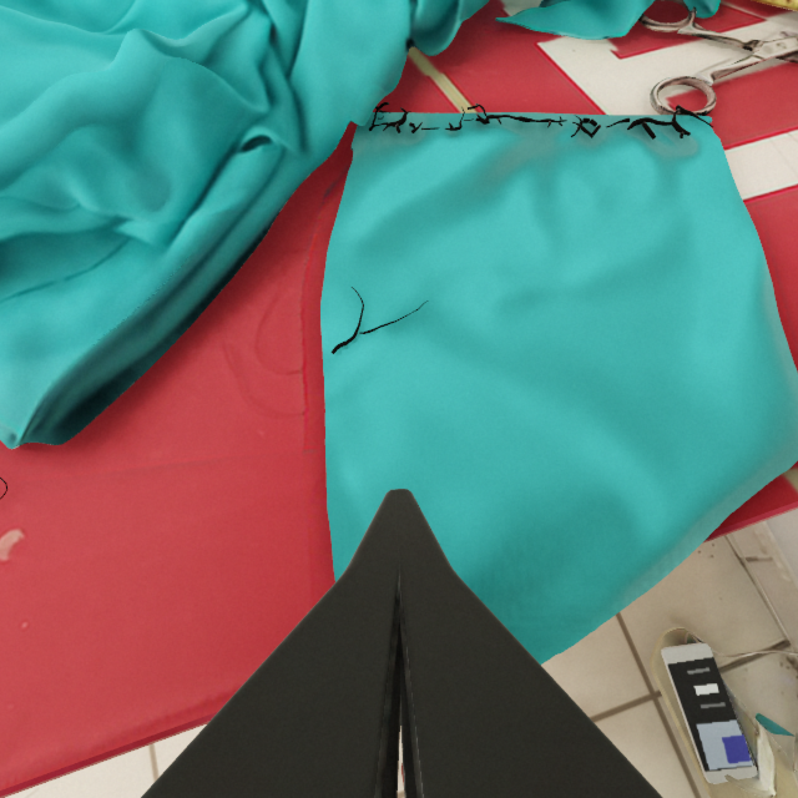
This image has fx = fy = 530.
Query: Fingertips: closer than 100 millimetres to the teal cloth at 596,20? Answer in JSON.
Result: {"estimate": false}
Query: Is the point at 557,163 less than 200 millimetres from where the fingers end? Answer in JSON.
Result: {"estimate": true}
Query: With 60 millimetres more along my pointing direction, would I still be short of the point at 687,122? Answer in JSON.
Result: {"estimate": true}
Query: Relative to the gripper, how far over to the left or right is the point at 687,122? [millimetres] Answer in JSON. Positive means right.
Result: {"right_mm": 106}
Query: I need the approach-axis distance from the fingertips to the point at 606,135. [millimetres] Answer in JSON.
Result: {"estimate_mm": 133}
